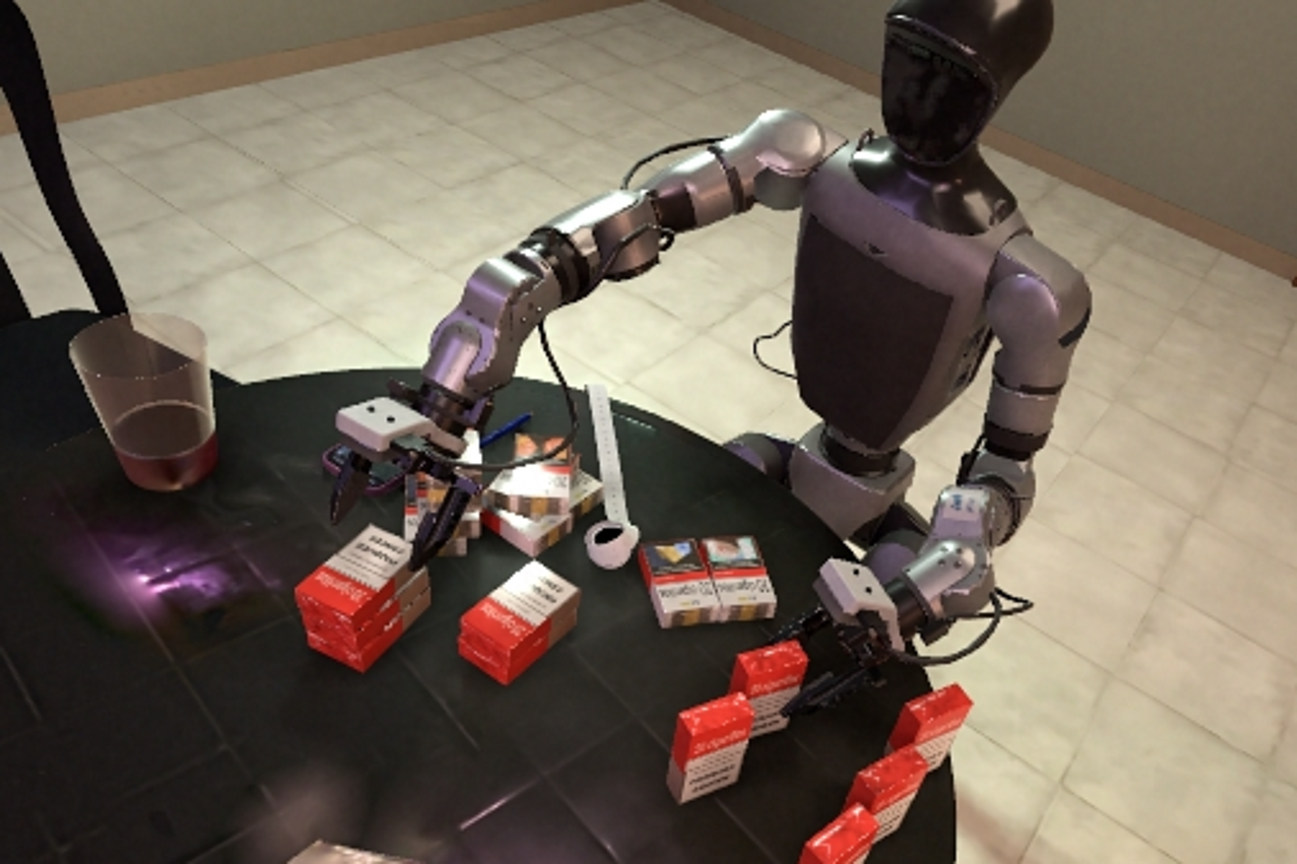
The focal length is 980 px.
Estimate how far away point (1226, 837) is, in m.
1.757
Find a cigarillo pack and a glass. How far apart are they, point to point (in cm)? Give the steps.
Cigarillo pack: at (383, 562), depth ≈ 82.4 cm
Glass: at (175, 449), depth ≈ 89.9 cm
Offset across the image ≈ 24.0 cm
Depth offset = 89.9 - 82.4 = 7.5 cm
Distance = sqrt(offset across the image^2 + depth offset^2) = sqrt(24.0^2 + 7.5^2) = 25.1 cm
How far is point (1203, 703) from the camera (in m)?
1.977
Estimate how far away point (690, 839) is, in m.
0.764
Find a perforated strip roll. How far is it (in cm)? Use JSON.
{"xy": [616, 549], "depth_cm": 93.7}
